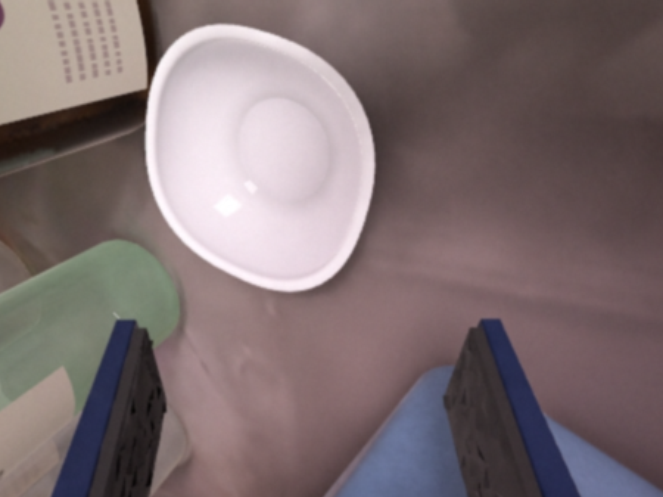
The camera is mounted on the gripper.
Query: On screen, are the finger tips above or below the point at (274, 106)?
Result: Below
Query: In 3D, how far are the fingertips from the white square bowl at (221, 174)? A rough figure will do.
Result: 6 inches
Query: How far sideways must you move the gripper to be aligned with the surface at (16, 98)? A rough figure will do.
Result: Left by 4 inches
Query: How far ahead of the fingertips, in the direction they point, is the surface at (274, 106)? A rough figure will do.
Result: 6 inches
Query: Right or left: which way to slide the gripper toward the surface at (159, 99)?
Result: Left
